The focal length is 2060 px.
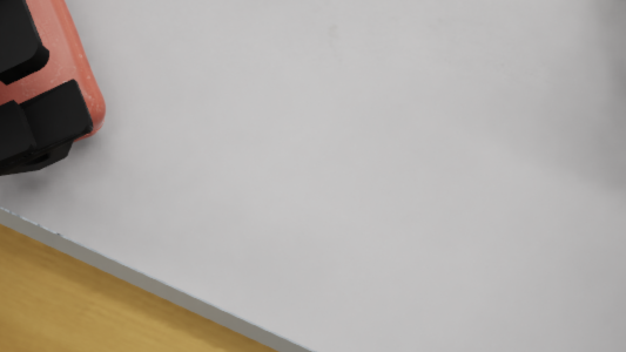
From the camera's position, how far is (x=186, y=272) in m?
0.812

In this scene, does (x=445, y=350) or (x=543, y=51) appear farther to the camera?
(x=543, y=51)

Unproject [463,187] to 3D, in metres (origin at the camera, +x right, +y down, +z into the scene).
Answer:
(0.061, 0.005, 0.841)

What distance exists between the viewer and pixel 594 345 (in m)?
0.824

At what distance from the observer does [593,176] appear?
850mm

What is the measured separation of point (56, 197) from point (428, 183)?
151 mm

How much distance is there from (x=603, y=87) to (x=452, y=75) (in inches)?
2.52

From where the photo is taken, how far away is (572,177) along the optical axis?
84.9 centimetres

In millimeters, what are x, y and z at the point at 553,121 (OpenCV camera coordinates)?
(100, -23, 857)

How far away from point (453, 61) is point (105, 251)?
0.553 ft

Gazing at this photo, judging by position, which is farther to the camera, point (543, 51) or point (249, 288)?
point (543, 51)

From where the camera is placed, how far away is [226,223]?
821 mm

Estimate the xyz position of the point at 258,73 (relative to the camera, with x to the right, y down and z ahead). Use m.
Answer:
(-0.022, -0.042, 0.847)

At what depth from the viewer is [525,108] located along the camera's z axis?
2.813 ft

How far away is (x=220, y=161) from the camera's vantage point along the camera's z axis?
831 mm

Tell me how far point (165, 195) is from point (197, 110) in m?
0.039

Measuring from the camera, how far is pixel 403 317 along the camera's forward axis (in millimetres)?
817

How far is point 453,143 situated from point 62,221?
0.164 m

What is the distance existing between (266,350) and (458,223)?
93 mm

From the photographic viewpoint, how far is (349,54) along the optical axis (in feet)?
2.806
